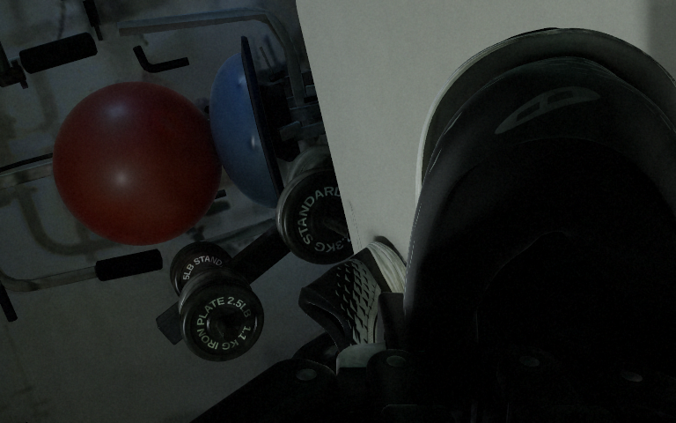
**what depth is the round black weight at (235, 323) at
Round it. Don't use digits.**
ninety-two centimetres

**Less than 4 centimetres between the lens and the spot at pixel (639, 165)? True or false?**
false

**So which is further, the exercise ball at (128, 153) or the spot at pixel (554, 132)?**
the exercise ball at (128, 153)

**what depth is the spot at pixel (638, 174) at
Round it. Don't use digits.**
ten centimetres

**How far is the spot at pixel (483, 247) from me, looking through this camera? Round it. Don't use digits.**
eleven centimetres

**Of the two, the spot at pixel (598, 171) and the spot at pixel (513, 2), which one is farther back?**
the spot at pixel (513, 2)

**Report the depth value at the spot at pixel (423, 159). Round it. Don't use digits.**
nineteen centimetres

